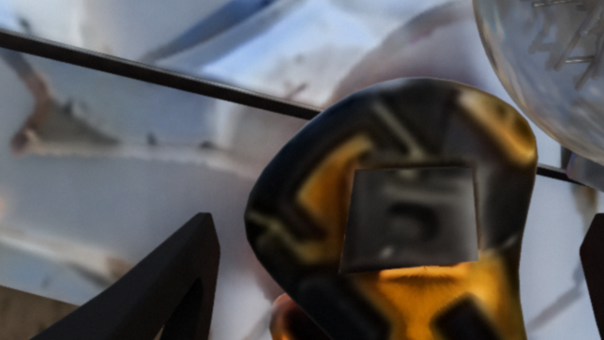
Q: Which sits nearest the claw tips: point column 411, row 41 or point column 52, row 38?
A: point column 411, row 41
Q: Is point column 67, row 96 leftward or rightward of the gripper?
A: left
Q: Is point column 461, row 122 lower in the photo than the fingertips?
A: no
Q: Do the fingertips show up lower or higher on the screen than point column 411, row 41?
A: lower
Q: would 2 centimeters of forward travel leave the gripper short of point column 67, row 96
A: yes
